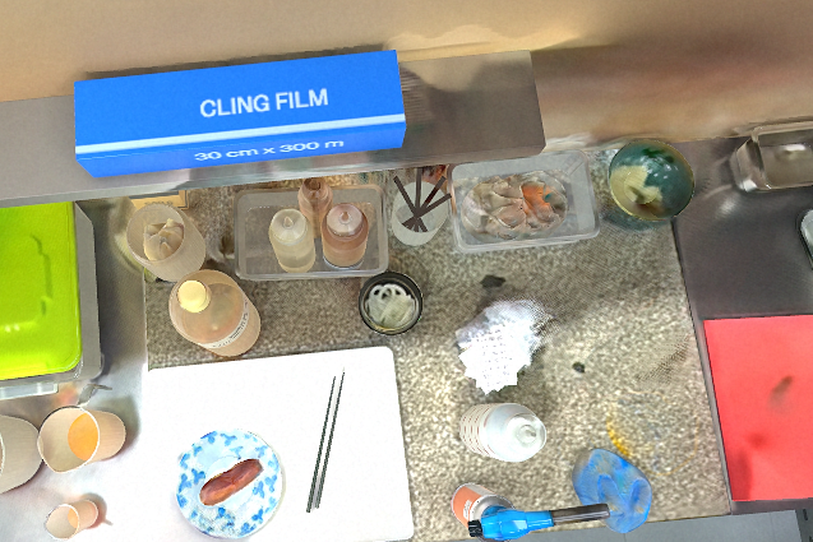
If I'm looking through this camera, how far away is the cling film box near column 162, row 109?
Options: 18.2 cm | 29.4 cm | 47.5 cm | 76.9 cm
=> 76.9 cm
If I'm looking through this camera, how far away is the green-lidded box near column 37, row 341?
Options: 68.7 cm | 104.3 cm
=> 104.3 cm
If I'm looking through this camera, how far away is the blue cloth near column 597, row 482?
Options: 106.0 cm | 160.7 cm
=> 106.0 cm
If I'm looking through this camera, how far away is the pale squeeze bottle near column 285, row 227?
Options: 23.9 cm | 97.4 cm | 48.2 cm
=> 97.4 cm
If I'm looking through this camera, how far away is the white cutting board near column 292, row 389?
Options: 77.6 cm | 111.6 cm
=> 111.6 cm
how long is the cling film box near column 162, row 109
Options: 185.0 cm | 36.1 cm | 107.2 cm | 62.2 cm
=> 36.1 cm
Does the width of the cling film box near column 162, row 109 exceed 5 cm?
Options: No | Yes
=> Yes
